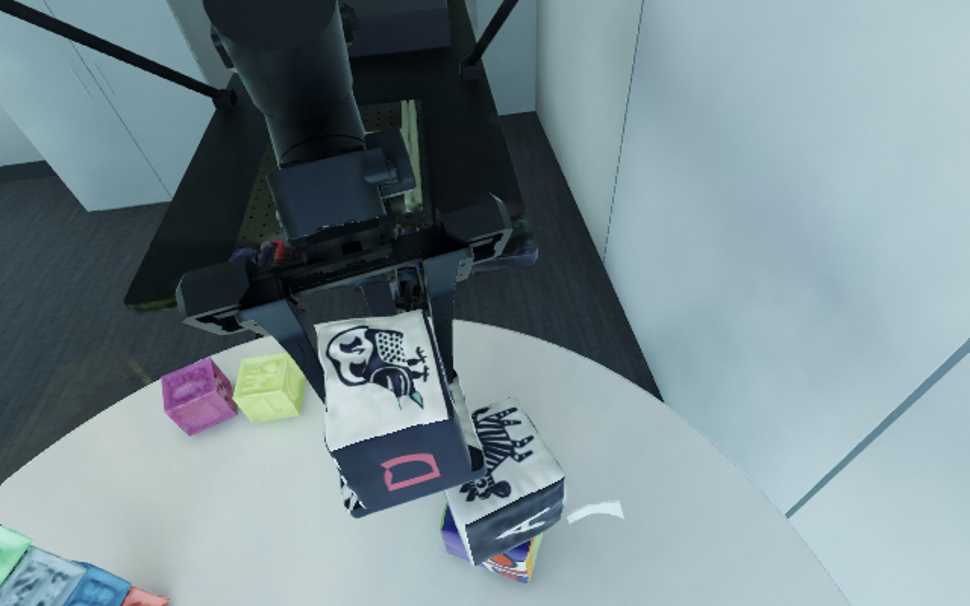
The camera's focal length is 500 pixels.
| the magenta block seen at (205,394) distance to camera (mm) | 539 |
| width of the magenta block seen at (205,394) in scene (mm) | 84 |
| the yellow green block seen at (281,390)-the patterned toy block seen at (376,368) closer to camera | patterned toy block |
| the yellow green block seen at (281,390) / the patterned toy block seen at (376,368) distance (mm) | 327 |
